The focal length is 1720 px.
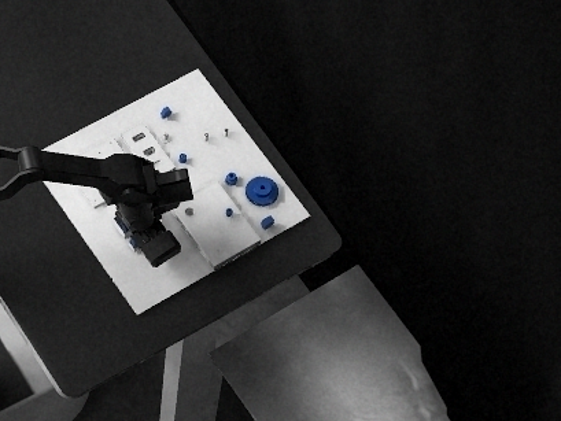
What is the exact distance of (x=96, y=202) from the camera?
3189mm

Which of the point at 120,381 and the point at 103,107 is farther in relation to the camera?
the point at 120,381

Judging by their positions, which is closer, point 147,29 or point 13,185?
point 13,185

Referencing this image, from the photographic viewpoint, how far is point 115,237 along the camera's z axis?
124.69 inches

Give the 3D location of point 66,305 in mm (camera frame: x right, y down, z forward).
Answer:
(-385, 170, 3101)

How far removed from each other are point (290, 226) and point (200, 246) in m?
0.18

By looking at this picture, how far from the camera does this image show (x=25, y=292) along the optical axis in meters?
3.10

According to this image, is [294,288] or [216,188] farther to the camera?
[294,288]

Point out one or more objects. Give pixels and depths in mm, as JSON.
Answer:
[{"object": "irregular flat sheet", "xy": [323, 381], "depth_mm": 3295}, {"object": "large blue gear", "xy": [264, 194], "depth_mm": 3217}]

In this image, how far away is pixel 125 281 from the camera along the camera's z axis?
312.7cm

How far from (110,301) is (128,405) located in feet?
2.93

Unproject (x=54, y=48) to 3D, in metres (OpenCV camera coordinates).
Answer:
(-0.441, -0.315, 3.357)

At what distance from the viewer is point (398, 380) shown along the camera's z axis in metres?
3.31

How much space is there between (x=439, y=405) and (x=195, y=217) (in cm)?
59.8

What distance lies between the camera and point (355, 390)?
10.804 feet

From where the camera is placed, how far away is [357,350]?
3.33 m

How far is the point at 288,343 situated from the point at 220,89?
0.51m

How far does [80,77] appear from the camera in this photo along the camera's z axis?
3.33 meters
